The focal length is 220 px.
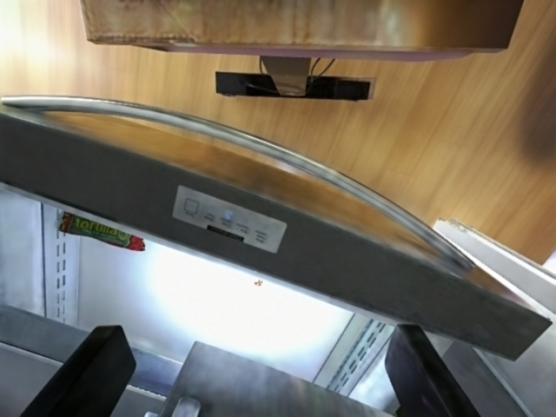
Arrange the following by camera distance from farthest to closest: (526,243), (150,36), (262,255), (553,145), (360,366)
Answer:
(526,243)
(553,145)
(360,366)
(150,36)
(262,255)

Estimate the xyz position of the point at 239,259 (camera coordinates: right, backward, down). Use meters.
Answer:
(-0.053, -0.309, 0.070)

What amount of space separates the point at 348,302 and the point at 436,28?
1.301 feet

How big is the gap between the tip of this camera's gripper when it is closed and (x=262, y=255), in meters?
0.219

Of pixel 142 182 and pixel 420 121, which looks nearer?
pixel 142 182

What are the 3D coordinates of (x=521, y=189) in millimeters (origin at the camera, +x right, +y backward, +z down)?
(1128, -1039, -86)

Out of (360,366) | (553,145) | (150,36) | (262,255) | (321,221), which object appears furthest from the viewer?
(553,145)

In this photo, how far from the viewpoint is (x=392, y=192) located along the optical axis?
43.04 inches

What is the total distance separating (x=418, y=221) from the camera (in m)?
0.327

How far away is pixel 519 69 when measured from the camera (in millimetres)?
894

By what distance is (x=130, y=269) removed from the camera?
20.94 inches

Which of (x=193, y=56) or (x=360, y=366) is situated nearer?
(x=360, y=366)

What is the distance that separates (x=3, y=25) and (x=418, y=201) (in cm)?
206.4

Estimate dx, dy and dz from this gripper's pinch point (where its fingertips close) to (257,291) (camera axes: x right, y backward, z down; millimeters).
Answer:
(-41, -431, 152)

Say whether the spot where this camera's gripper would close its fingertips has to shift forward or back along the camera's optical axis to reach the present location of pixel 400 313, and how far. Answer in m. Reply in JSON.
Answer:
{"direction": "forward", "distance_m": 0.227}

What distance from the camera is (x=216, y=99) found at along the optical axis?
102.3 cm

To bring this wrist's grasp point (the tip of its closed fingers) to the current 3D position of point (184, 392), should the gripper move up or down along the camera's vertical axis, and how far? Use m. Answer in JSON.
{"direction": "down", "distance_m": 0.186}

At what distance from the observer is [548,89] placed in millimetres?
907

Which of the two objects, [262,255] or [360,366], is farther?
[360,366]

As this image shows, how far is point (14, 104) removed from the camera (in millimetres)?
320

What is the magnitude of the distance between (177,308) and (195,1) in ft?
1.993

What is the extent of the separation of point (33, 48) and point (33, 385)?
1396 mm

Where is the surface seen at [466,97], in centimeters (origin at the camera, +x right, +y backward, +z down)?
(78.7, -93.9, -46.3)

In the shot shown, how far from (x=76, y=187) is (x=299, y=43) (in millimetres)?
364

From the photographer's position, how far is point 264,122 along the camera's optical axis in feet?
3.407

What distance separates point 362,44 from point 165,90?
3.285 ft

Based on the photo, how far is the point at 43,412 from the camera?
0.048m
